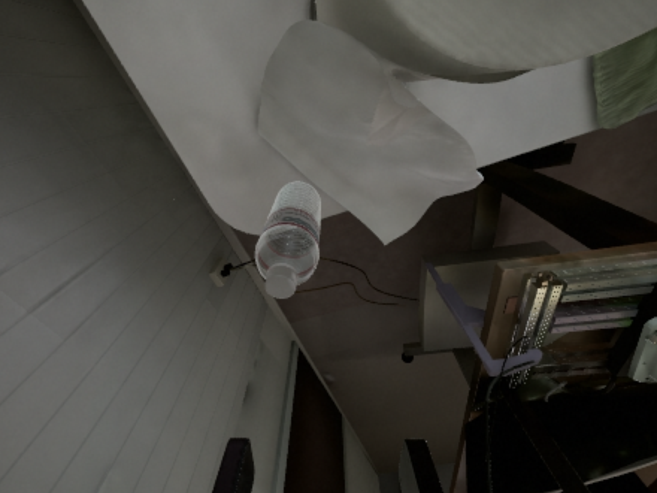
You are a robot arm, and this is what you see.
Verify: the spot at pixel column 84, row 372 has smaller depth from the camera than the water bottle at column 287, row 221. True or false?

False.

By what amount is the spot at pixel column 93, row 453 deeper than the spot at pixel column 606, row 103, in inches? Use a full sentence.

The difference in camera distance, the spot at pixel column 93, row 453 minus the spot at pixel column 606, row 103, is 8 inches.

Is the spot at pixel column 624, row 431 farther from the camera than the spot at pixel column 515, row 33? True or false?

True.

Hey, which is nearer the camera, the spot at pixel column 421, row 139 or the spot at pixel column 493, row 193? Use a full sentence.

Of the spot at pixel column 421, row 139 and the spot at pixel column 493, row 193, the camera is closer to the spot at pixel column 421, row 139.

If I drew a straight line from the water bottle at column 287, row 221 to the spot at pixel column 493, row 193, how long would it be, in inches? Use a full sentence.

The spot at pixel column 493, row 193 lies at a distance from the water bottle at column 287, row 221 of about 39 inches.

